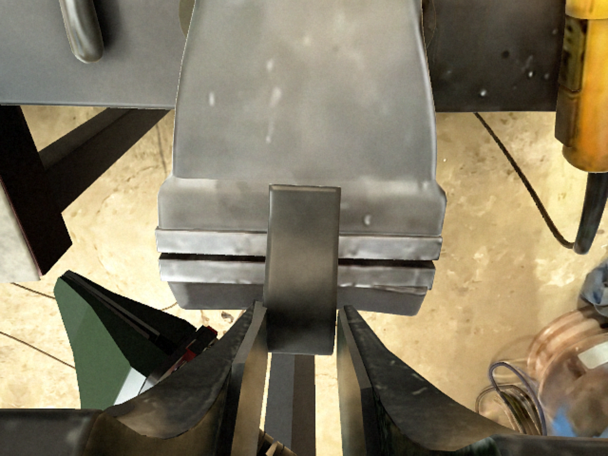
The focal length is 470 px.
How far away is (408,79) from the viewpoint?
18.9 centimetres

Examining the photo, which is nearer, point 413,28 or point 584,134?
point 413,28

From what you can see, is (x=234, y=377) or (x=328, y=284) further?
(x=328, y=284)

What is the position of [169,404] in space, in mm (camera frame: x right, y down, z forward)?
(-22, 29, 77)

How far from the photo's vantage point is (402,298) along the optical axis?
210 mm

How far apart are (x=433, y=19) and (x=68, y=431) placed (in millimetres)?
339

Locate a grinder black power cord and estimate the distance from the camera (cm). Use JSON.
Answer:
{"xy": [509, 157], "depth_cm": 60.0}

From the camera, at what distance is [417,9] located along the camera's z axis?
19.0 centimetres

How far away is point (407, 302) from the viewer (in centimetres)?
21.1

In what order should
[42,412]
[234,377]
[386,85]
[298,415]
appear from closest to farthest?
[42,412], [234,377], [386,85], [298,415]

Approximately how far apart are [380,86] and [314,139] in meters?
0.033

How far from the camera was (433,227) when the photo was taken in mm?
196

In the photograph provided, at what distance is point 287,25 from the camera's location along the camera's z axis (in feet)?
0.606

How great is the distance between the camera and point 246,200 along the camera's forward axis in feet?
0.632

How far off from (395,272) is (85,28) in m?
0.262

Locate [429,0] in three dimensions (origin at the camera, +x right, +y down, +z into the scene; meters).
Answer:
(0.083, -0.151, 0.310)

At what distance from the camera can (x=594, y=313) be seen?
1.513 meters

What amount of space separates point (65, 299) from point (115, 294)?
27mm
